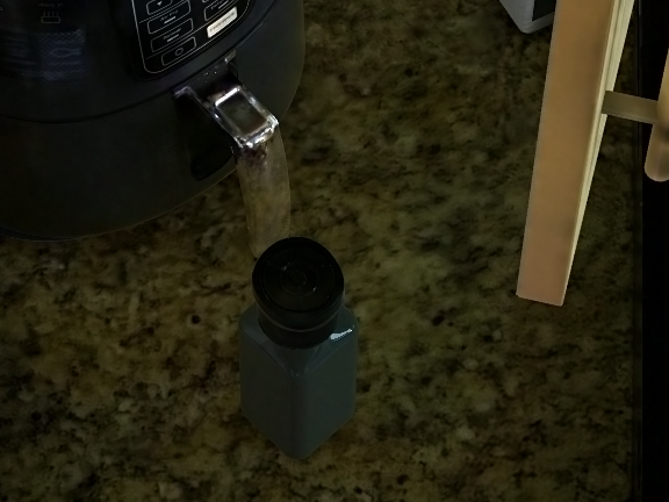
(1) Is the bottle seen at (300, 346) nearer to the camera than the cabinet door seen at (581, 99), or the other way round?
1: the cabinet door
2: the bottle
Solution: 1
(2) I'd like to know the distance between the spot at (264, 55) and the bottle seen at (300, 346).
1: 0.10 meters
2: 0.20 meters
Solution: 2
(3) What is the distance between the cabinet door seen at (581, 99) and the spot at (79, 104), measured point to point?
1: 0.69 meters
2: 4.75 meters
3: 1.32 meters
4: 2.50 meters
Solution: 1
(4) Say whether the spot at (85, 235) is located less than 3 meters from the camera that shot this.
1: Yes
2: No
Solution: 1
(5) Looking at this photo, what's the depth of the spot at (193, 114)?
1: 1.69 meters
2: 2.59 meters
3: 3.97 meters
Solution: 1
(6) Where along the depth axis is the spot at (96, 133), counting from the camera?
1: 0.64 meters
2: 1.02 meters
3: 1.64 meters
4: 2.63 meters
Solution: 3
